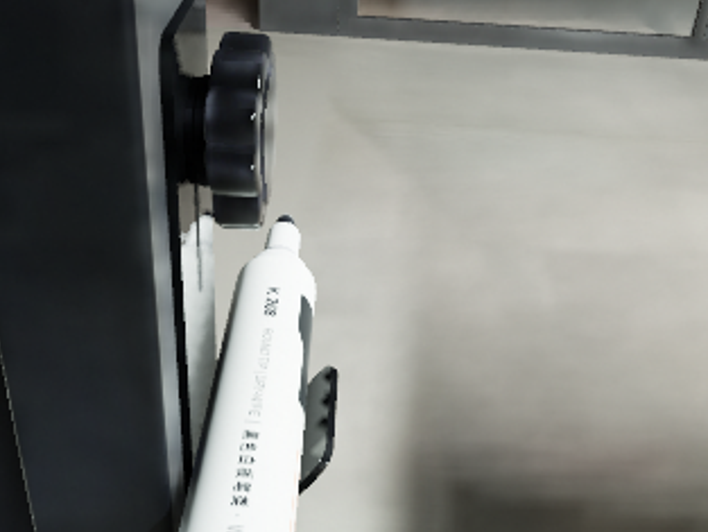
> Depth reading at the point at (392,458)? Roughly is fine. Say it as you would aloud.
one hundred thirty-eight centimetres
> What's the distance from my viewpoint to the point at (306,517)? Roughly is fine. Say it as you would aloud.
one hundred twenty-six centimetres
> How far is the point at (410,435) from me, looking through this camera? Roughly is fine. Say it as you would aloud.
one hundred forty-three centimetres
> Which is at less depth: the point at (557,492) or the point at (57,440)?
the point at (57,440)
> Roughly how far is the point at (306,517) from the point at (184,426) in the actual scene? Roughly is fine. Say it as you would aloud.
one hundred eighteen centimetres
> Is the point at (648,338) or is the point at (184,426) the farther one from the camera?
the point at (648,338)
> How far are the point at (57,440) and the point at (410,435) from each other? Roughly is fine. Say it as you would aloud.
one hundred thirty-four centimetres
